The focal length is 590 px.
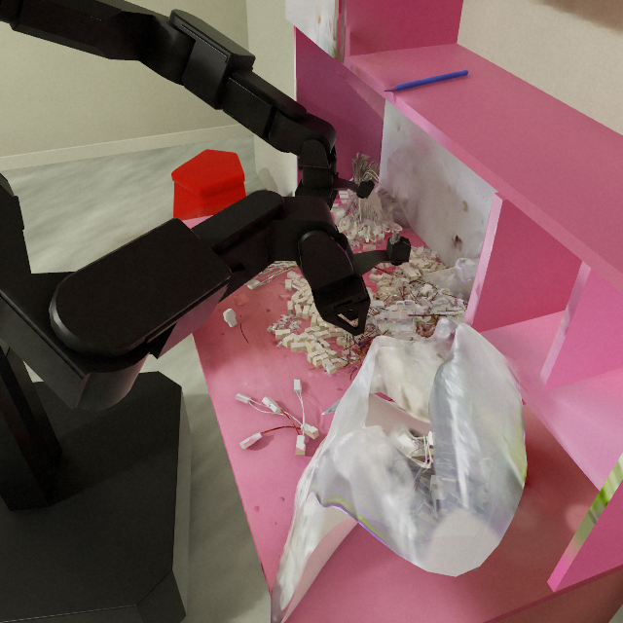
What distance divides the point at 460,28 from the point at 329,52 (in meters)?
0.210

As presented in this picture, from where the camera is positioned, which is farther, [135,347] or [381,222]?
[381,222]

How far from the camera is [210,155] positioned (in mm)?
2459

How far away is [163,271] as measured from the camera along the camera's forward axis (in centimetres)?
53.4

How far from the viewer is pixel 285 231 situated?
683mm

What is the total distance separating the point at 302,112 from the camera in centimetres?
101.9

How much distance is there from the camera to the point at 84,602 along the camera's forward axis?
109.8 centimetres

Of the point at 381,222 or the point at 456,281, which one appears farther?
the point at 381,222

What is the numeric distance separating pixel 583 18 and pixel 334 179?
51.0cm

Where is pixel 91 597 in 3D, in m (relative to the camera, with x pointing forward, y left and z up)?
(1.105, 0.411, -0.533)

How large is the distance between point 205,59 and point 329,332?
52.4cm

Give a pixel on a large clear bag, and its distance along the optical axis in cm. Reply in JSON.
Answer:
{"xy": [472, 401], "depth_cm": 56.1}

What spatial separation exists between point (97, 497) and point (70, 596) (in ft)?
0.680

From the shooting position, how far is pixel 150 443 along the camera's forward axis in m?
1.373

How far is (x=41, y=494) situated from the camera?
1218 mm

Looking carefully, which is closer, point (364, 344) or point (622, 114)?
point (622, 114)

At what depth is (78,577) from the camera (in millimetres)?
1133

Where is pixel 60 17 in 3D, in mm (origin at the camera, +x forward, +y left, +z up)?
(916, 388, 455)
